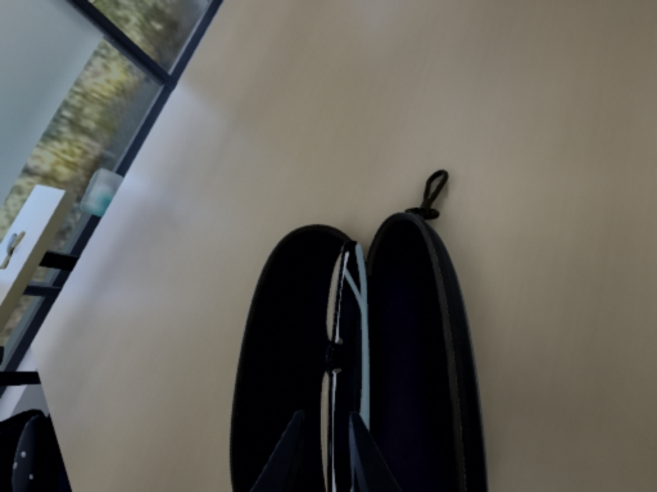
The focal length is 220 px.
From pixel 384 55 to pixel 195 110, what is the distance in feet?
1.192

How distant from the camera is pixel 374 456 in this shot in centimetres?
6.2

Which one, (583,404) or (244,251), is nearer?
(583,404)

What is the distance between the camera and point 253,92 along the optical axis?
1.105ft

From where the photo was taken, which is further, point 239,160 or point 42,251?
point 42,251

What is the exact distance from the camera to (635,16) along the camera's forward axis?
0.139 meters

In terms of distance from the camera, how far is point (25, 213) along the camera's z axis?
3.357 feet

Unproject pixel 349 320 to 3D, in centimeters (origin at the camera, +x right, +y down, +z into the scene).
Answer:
(1.5, 5.2, 15.5)

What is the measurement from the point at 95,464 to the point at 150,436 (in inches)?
3.64

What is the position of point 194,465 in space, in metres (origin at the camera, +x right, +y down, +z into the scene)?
(-0.108, 0.177, 0.180)

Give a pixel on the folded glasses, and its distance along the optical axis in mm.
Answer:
[327,436], 109 mm

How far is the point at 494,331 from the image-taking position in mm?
122

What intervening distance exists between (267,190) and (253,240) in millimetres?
59

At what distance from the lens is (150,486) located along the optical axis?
0.633 ft

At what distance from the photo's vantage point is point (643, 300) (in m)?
0.102

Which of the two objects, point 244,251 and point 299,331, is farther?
point 244,251

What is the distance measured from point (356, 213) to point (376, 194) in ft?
0.074

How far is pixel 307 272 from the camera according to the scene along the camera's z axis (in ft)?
0.548
